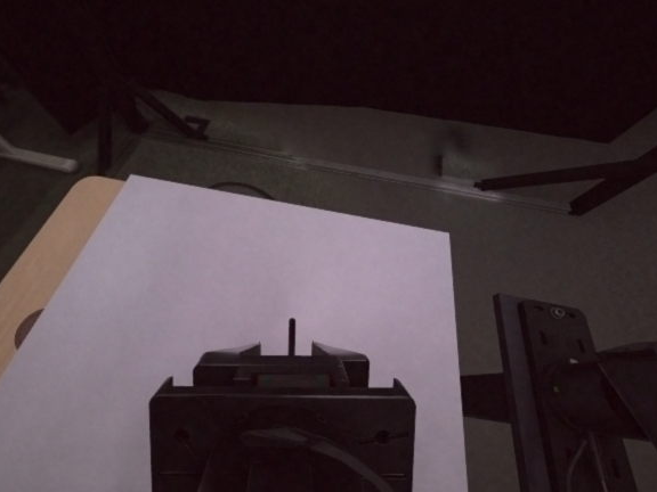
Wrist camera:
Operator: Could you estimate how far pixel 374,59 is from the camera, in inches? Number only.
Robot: 59.2
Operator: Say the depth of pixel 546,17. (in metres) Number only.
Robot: 1.338
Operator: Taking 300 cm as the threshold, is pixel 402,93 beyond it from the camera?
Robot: No
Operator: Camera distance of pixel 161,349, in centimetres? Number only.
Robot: 28.7
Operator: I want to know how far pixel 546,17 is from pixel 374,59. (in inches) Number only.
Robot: 27.9
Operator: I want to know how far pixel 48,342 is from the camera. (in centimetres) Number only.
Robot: 26.6
